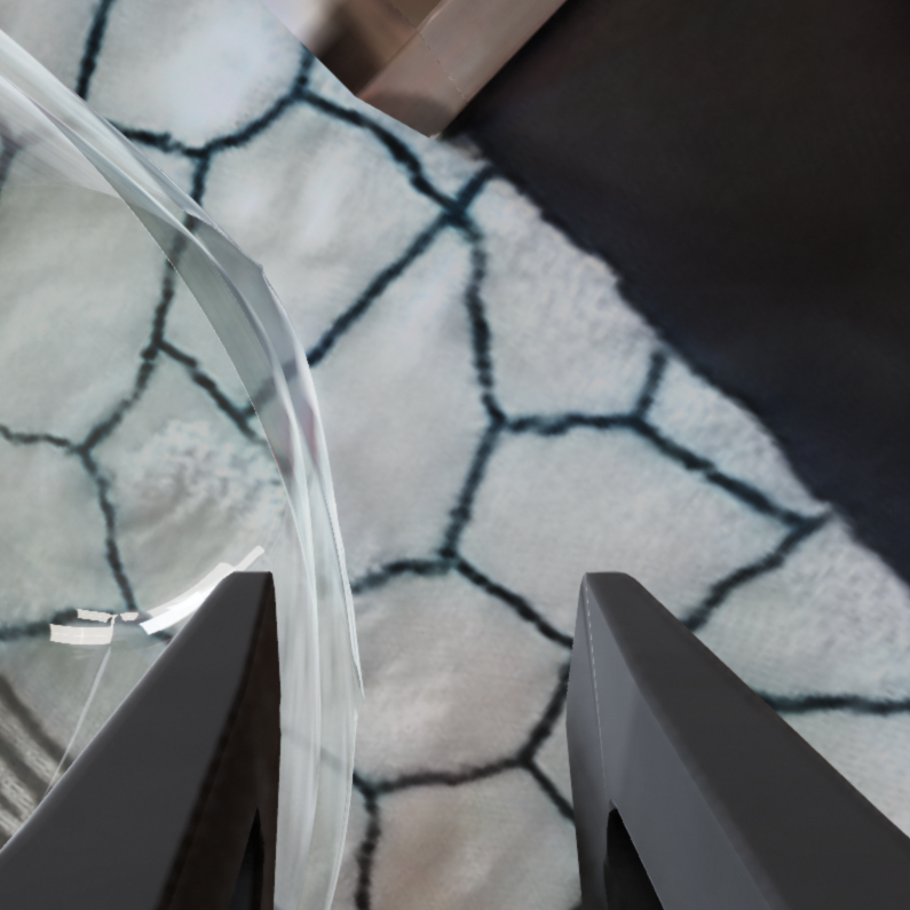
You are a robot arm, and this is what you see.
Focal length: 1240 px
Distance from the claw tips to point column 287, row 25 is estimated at 4 centimetres.
